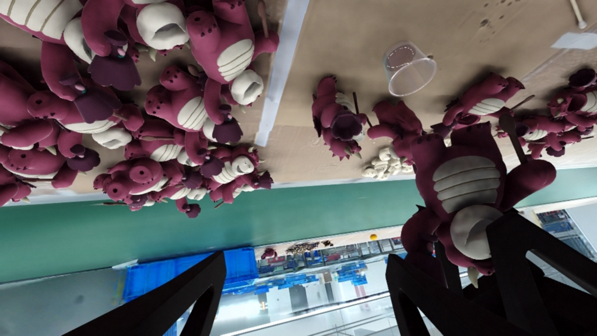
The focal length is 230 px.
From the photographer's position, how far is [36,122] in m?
0.157

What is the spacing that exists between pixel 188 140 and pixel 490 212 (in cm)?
21.4

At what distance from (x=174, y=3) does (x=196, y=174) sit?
0.588ft

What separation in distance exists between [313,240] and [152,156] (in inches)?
36.50

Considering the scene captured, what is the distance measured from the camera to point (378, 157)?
39.4cm

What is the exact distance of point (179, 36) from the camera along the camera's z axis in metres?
0.128

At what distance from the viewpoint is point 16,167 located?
0.186 m

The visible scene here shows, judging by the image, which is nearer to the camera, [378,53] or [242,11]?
[242,11]

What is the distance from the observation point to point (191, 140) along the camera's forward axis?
0.663ft

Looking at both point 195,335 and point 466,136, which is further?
point 466,136

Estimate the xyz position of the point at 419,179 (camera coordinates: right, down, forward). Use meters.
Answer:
(0.070, 0.007, 0.132)

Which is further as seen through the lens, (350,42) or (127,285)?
(127,285)

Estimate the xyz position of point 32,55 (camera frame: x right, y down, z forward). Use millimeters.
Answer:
(-177, -75, 153)

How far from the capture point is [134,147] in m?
0.205

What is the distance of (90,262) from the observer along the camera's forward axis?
0.678 metres

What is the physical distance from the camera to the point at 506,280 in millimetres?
96

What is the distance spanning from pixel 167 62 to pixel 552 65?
16.05 inches

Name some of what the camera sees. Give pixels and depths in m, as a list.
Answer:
- toy dragon (135, 179): 0.200 m
